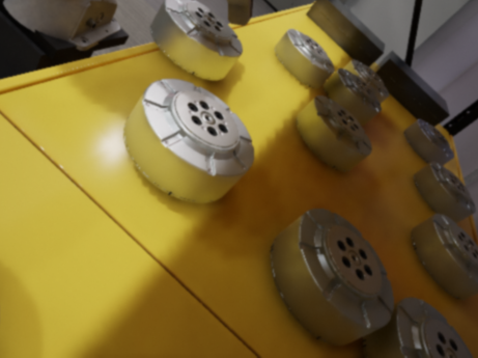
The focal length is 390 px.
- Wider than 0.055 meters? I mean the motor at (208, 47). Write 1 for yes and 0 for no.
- 1
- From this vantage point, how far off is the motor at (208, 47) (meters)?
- 0.366 meters
